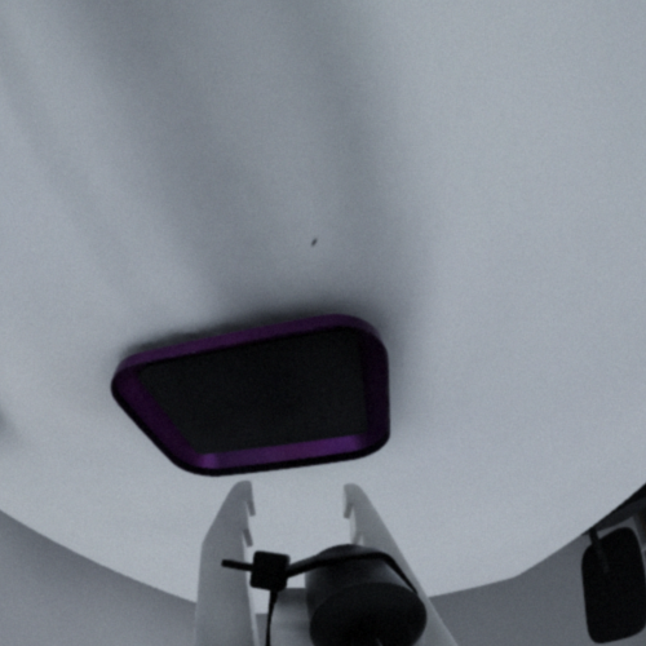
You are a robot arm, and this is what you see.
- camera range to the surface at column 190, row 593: 50.6 centimeters
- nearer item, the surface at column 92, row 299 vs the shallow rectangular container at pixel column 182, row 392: the surface at column 92, row 299
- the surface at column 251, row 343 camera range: 13.3 centimeters
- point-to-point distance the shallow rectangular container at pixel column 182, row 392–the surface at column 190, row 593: 59.5 centimeters
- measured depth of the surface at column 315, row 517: 25.5 centimeters
